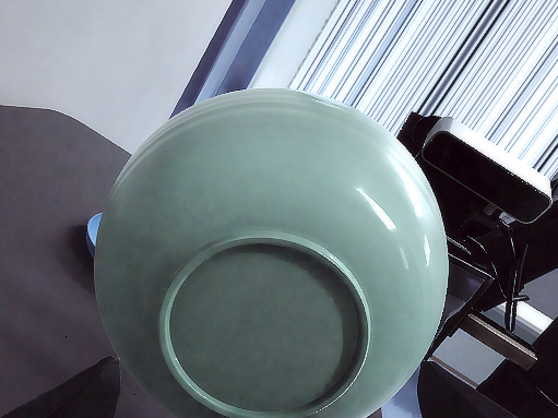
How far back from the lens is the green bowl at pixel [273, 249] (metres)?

roughly 0.136 m

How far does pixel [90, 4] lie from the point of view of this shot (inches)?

roughly 36.9 in

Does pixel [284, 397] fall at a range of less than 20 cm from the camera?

yes

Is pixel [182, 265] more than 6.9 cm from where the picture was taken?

yes

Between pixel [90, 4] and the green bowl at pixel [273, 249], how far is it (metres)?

roughly 0.961 m

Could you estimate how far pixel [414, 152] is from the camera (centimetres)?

roughly 33.2 cm

